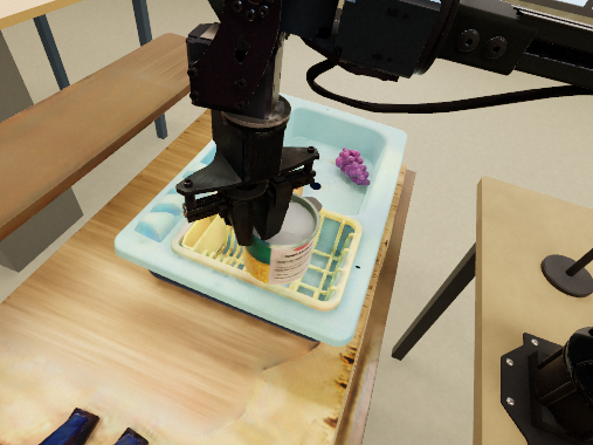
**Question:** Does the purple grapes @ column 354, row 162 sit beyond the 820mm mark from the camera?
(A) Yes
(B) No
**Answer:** B

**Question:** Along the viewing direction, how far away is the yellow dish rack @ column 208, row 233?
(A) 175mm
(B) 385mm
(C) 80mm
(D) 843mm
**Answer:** B

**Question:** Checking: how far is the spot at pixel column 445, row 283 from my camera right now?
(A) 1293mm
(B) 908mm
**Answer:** B

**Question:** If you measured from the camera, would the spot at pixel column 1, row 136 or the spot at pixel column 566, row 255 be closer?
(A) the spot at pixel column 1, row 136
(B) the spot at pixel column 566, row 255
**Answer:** A

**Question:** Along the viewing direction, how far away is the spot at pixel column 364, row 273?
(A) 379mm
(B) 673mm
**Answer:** A

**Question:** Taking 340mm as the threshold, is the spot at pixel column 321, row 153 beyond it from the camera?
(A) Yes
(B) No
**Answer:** A

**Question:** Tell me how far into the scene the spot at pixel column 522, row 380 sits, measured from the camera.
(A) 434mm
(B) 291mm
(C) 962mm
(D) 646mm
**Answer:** A

